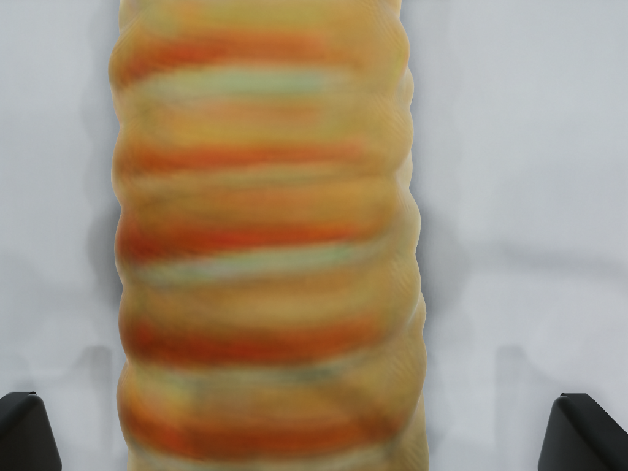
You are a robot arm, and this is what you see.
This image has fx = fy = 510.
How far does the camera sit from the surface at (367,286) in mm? roughly 91 millimetres
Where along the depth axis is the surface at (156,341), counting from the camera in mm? roughly 90 millimetres
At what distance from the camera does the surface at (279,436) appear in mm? roughly 86 millimetres
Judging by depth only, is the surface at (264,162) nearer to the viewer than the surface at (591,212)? yes
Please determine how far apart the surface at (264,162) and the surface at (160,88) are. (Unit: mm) roughly 23 millimetres
